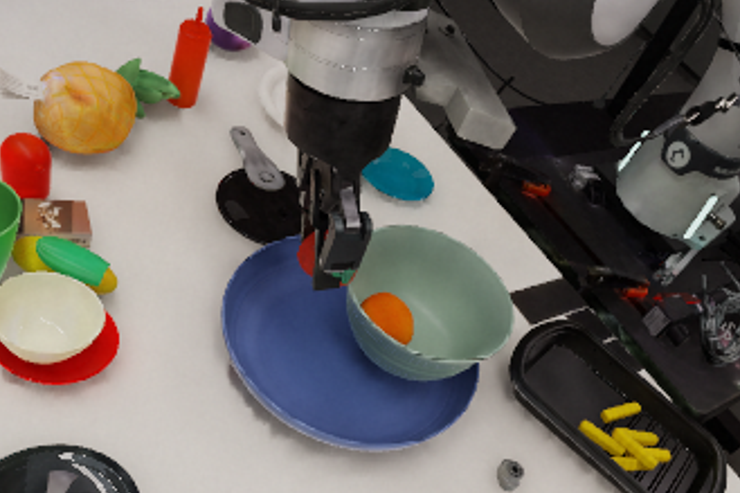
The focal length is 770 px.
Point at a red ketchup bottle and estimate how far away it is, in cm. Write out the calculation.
Pixel: (187, 64)
Opposite edges: (178, 107), (201, 7)
Apparent size = sqrt((201 - 178)^2 + (107 - 7)^2) = 103 px
True size ≈ 11.6 cm
Distance from the camera = focal length * true size / apparent size = 770 * 11.6 / 103 = 86.7 cm
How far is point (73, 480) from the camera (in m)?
0.53
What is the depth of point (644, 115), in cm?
146.8
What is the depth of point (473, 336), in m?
0.77
